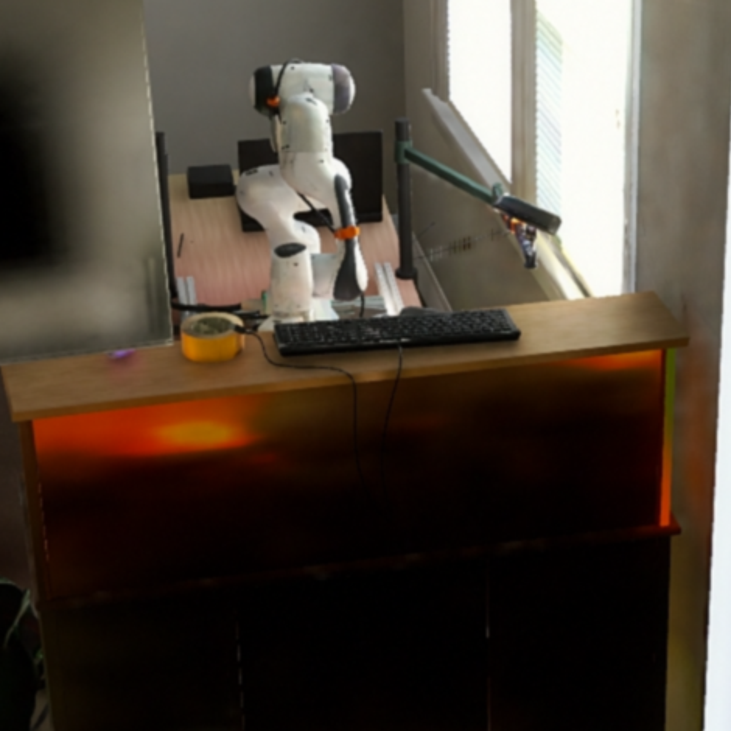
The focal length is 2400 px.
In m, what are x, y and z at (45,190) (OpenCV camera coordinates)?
(-0.546, -0.299, 4.101)

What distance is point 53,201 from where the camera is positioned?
13.488 ft

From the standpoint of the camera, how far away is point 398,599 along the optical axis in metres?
4.654

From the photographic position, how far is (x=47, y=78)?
13.195 ft

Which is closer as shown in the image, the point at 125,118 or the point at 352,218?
the point at 125,118

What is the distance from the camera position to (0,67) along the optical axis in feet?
13.124

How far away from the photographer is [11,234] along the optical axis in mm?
4122

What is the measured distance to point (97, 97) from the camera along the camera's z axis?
13.287ft

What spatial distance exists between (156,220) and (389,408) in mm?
575

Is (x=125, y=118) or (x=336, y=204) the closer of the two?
(x=125, y=118)

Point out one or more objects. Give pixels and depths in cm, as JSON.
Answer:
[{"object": "orange tape roll", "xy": [215, 344], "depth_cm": 442.2}, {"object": "black keyboard", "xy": [482, 328], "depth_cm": 447.6}]

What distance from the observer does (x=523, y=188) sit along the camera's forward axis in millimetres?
5848

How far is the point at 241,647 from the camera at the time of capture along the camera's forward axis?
15.215 ft

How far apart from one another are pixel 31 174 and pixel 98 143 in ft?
0.413

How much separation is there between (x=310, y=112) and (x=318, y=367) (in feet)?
2.477

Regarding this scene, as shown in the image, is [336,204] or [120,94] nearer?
[120,94]

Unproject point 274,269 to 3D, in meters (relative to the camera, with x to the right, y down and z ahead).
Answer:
(-0.186, -0.195, 4.903)

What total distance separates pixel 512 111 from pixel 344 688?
5.622 ft
